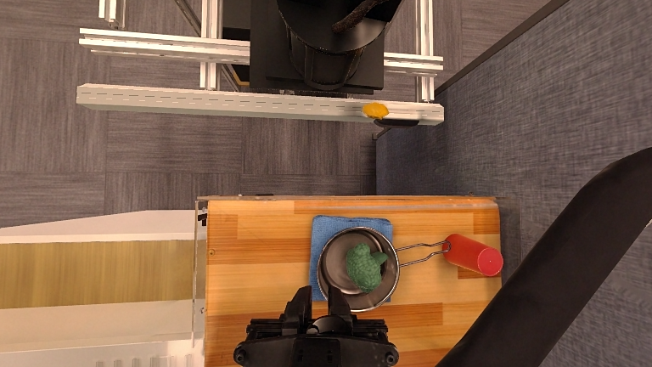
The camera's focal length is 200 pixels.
What's the camera's distance to the red cup at 493,262?
Options: 23 centimetres | 11 centimetres
=> 23 centimetres
Is the white furniture panel at 95,225 more distant from the camera than 17 centimetres?
Options: Yes | No
=> Yes
Which of the spot at pixel 401,234 or the green toy broccoli at 362,264 is the shorter distance from the camera?
Options: the spot at pixel 401,234 | the green toy broccoli at 362,264
=> the green toy broccoli at 362,264
Looking at this photo, what's the depth of the spot at pixel 218,351?
Options: 7 centimetres | 13 centimetres | 25 centimetres | 48 centimetres
=> 25 centimetres
The spot at pixel 422,359: less than 20 centimetres from camera?
Options: Yes | No
=> No
